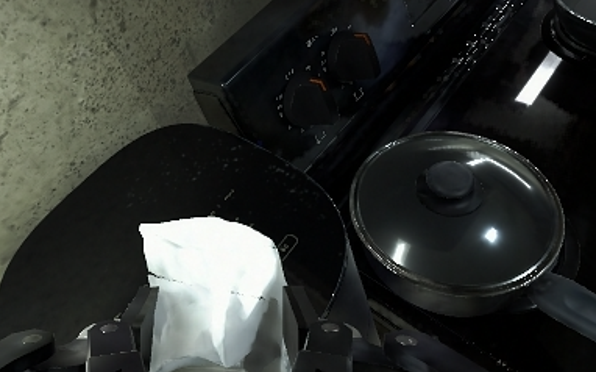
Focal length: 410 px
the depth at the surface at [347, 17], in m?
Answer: ~0.428 metres
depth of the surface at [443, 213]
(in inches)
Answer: ~16.8 inches
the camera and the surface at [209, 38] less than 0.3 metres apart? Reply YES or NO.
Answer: NO
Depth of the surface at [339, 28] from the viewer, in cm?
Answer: ~42.4 centimetres
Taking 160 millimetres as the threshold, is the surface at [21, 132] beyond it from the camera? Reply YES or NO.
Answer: YES
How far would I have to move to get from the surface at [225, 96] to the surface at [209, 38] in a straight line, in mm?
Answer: ~135 millimetres
